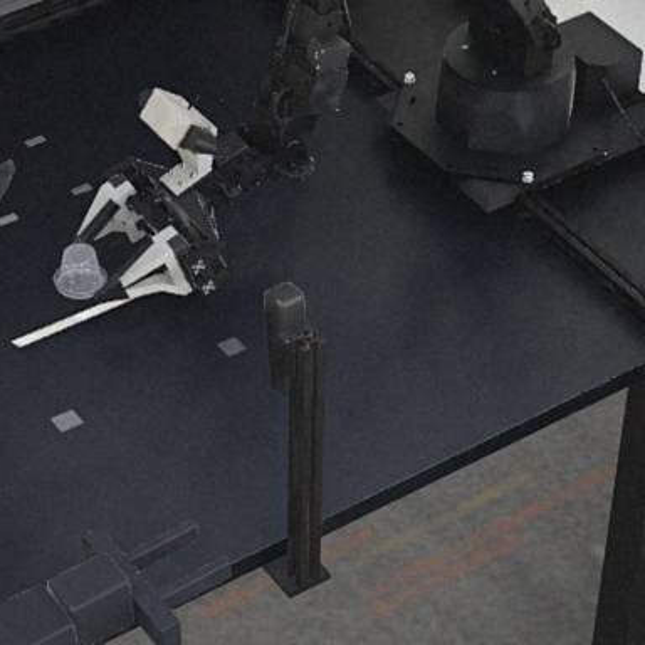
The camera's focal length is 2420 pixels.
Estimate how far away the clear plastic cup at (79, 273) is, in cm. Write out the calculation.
Physical span ≈ 4.4 cm
Edges: (79, 243), (79, 293)
Apparent span = 293 - 243 = 50 px
Depth = focal length * physical span / apparent span = 2420 * 4.4 / 50 = 213.0 cm
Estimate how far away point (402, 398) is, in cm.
208.4
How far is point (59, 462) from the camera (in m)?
2.032
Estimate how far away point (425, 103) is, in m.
2.335
